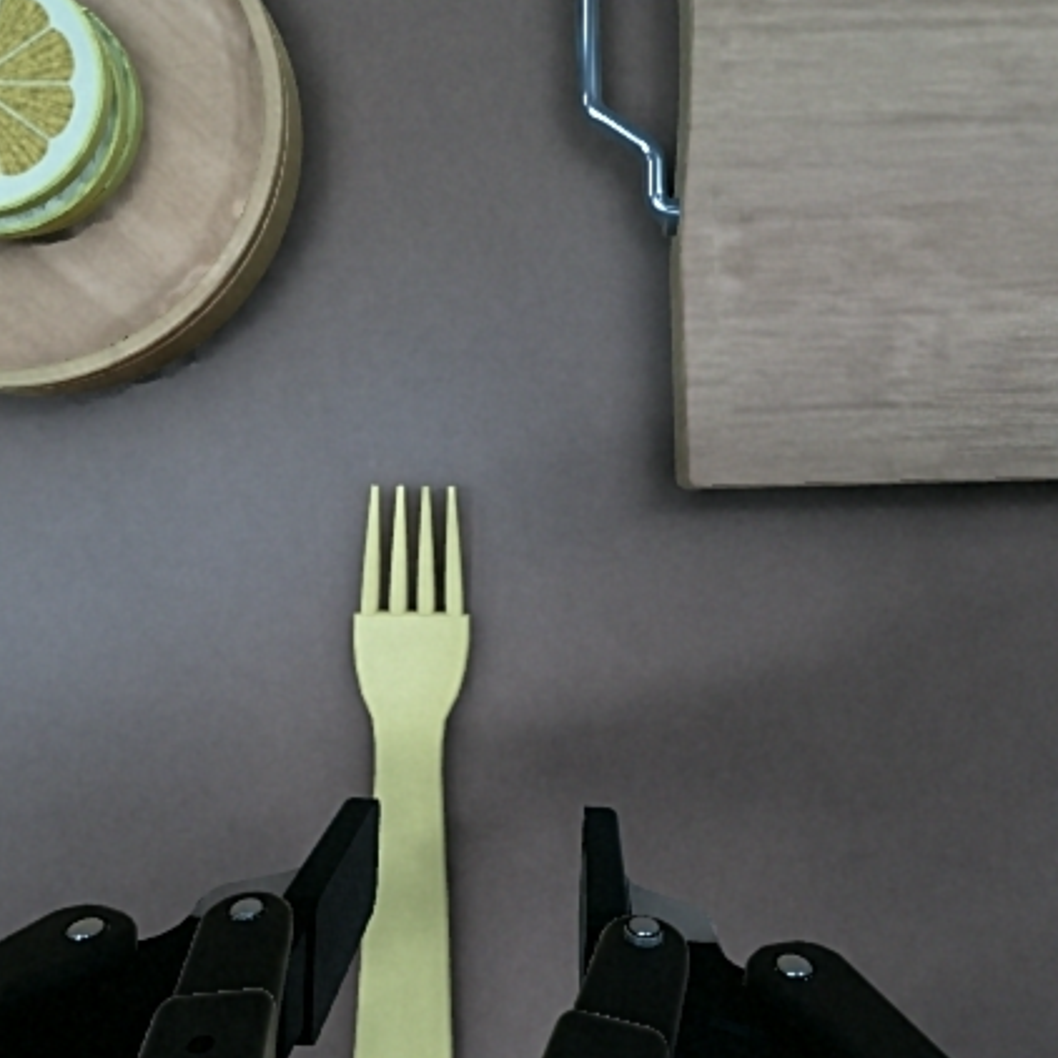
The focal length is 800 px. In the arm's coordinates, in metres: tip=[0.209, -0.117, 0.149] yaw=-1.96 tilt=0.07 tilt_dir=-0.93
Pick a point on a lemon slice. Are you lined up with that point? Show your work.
Lemon slice: at (3, 121)
Where the gripper would land: (496, 765)
Error right in the picture ≈ -0.113 m
Error up in the picture ≈ 0.145 m
Picture right, in the arm's axes = (cos(yaw), sin(yaw)) = (cos(-1.96), sin(-1.96)) = (-0.379, -0.925)
Picture up, in the arm's axes = (-sin(yaw), cos(yaw)) = (0.925, -0.379)
Move = error right × picture right + error up × picture up = -0.113 × (-0.379, -0.925) + 0.145 × (0.925, -0.379) = (0.177, 0.050) m
Goal = tip + move = (0.209, -0.117) + (0.177, 0.050) = (0.386, -0.067) m
Length of the move = √(0.177² + 0.050²) = 0.184 m
Lined up (within 0.02 m)? 0.184 ≥ 0.02, so no
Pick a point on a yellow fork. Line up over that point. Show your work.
Yellow fork: at (387, 655)
Where the gripper would land: (496, 765)
Error right in the picture ≈ -0.028 m
Error up in the picture ≈ 0.028 m
Picture right, in the arm's axes = (cos(yaw), sin(yaw)) = (cos(-1.96), sin(-1.96)) = (-0.379, -0.925)
Picture up, in the arm's axes = (-sin(yaw), cos(yaw)) = (0.925, -0.379)
Move = error right × picture right + error up × picture up = -0.028 × (-0.379, -0.925) + 0.028 × (0.925, -0.379) = (0.037, 0.015) m
Goal = tip + move = (0.209, -0.117) + (0.037, 0.015) = (0.246, -0.102) m
Length of the move = √(0.037² + 0.015²) = 0.040 m
Lined up already (within 0.02 m)? 0.040 ≥ 0.02, so no
